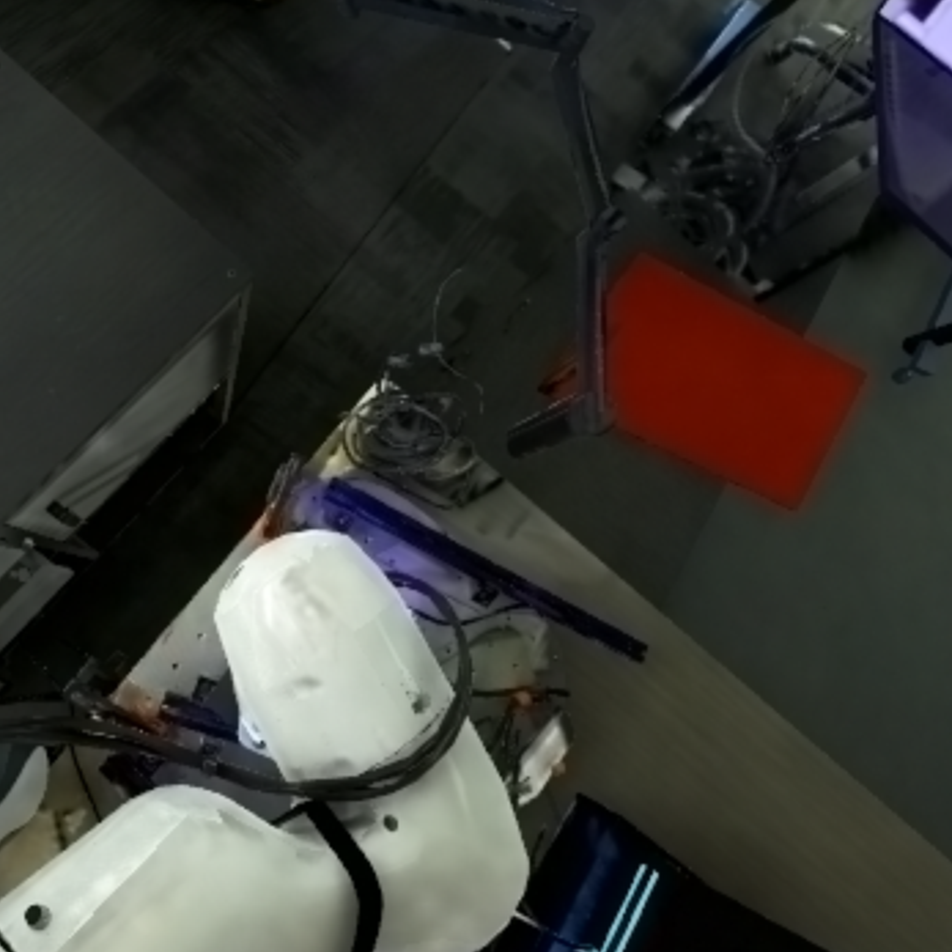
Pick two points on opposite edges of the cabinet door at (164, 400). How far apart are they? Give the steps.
True size ≈ 37.4 cm
Endpoints: (34, 531), (235, 330)
Size in pixels = √((235 - 34)² + (531 - 330)²) = 284 px
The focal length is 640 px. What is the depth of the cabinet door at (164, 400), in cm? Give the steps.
Distance from the camera = focal length · true size / size in pixels = 640 · 37.4 / 284 = 84.3 cm
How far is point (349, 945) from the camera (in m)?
0.291
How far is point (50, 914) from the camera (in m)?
0.238
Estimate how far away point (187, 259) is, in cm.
76.5
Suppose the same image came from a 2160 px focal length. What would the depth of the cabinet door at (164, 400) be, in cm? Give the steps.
Distance from the camera = focal length · true size / size in pixels = 2160 · 37.4 / 284 = 284.5 cm
